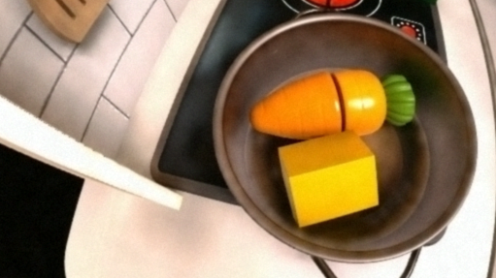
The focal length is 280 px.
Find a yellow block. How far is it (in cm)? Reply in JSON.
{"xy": [323, 171], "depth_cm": 11.5}
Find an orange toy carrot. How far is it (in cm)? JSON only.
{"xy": [284, 112], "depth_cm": 13.4}
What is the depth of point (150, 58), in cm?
20.0
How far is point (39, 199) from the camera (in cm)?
78.6
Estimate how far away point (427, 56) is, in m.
0.112
